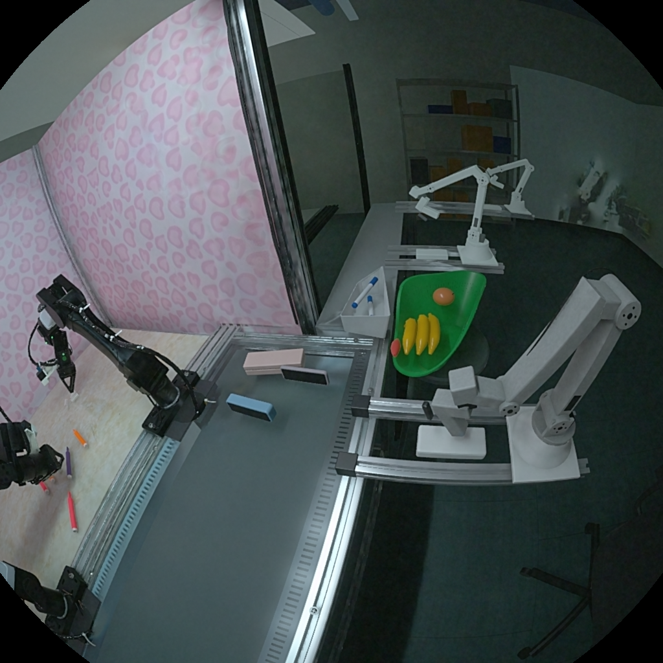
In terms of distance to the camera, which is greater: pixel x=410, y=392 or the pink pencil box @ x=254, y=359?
Pixel x=410, y=392.
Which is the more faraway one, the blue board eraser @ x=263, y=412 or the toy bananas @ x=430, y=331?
The toy bananas.
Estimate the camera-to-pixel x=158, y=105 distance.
Approx. 44.3 cm.
